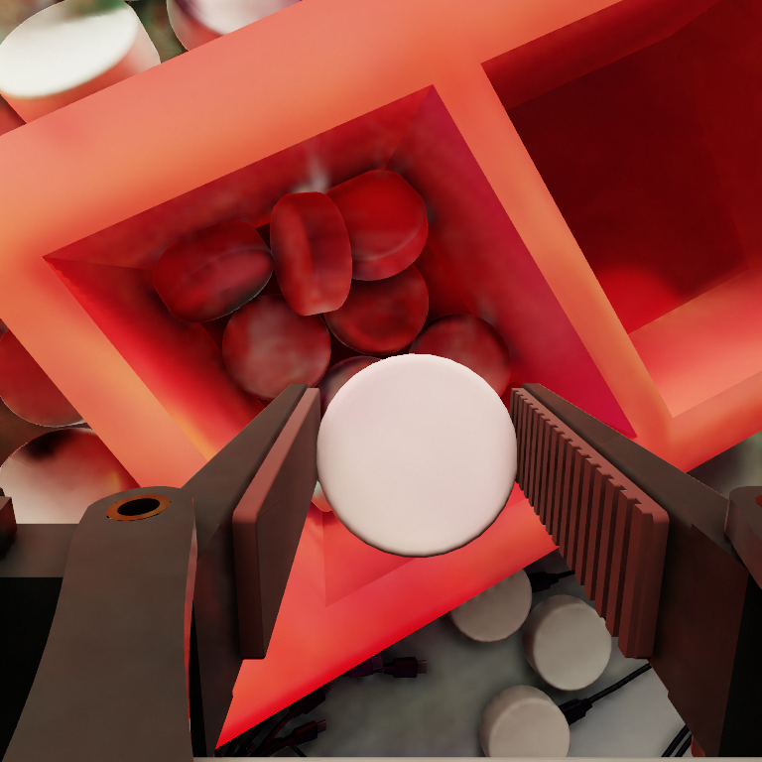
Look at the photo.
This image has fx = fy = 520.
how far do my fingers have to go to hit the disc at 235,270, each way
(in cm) Move the gripper 6.8 centimeters left, 3.9 centimeters up and 8.9 centimeters forward.
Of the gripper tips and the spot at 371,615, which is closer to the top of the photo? The gripper tips are closer to the top edge than the spot at 371,615.
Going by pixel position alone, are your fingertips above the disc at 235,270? No.
